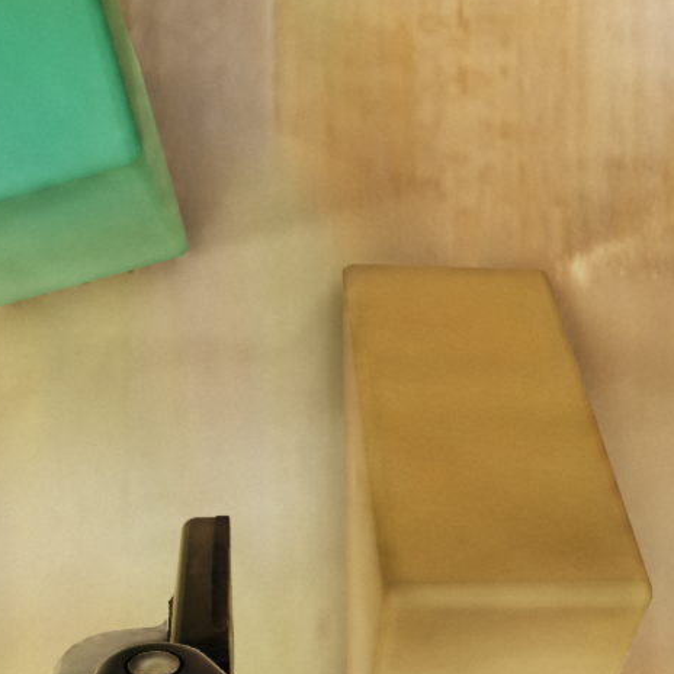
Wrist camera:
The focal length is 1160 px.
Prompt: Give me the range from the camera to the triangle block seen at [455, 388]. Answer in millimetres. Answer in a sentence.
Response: The camera is separated from the triangle block seen at [455, 388] by 187 millimetres.

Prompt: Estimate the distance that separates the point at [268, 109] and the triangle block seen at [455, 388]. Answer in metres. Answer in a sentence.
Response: The triangle block seen at [455, 388] lies at a distance from the point at [268, 109] of about 0.064 metres.

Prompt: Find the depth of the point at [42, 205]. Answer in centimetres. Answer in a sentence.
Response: In this image, the depth of the point at [42, 205] is roughly 14.3 centimetres.

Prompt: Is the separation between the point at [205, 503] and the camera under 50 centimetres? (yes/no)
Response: yes

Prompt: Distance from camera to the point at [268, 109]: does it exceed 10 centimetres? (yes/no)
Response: yes

